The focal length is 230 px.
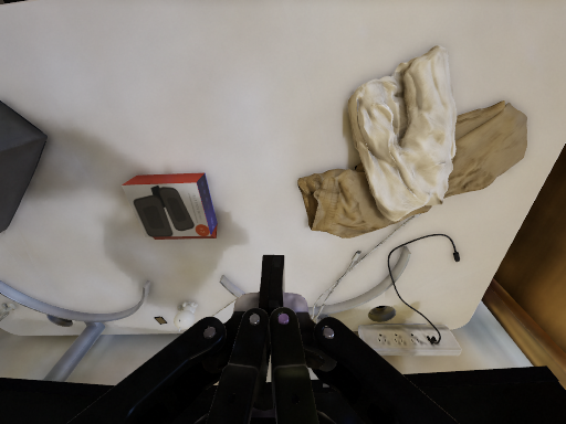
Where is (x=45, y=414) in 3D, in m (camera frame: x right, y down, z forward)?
(-0.399, 0.341, 0.381)

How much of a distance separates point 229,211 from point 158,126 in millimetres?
182

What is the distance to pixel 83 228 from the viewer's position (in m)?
0.473

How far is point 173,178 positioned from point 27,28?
0.842 ft

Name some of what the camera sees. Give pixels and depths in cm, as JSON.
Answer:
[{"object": "black cable", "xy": [456, 257], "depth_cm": 46.4}]

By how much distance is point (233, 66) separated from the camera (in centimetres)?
31.4

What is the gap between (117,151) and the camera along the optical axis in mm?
385

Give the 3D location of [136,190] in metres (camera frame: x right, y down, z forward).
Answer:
(-0.241, -0.035, 0.372)

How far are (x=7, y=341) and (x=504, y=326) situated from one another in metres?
1.425

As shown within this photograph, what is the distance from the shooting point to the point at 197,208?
385 millimetres

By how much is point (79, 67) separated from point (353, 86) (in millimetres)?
391

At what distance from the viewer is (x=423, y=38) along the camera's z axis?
289 mm

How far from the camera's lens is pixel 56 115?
35.8cm

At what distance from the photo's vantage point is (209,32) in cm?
29.5

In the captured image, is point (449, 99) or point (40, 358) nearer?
point (449, 99)

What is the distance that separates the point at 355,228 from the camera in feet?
1.252

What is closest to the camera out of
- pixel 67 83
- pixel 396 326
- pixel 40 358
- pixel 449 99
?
pixel 449 99
